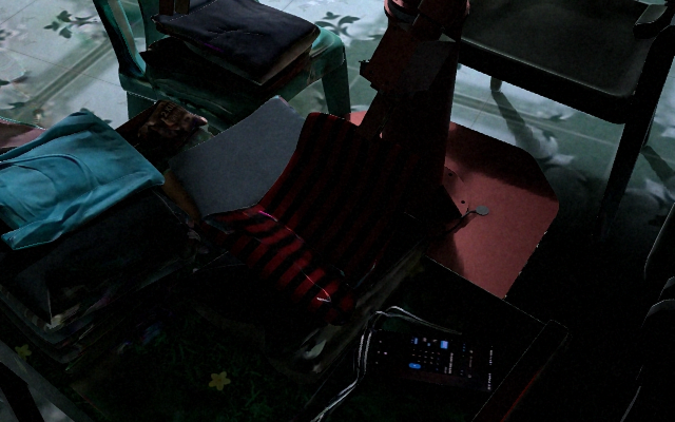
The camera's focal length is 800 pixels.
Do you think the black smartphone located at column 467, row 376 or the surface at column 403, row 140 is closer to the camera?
black smartphone located at column 467, row 376
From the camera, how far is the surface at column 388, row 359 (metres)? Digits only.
1.06
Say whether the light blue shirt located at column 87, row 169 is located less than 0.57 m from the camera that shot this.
Nope
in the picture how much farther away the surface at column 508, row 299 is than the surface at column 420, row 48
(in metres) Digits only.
0.66
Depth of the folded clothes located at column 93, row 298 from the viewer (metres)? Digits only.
0.99
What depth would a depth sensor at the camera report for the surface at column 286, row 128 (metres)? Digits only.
1.34
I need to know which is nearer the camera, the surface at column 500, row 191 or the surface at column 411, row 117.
surface at column 411, row 117
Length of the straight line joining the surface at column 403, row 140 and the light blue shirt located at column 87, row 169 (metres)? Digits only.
0.64
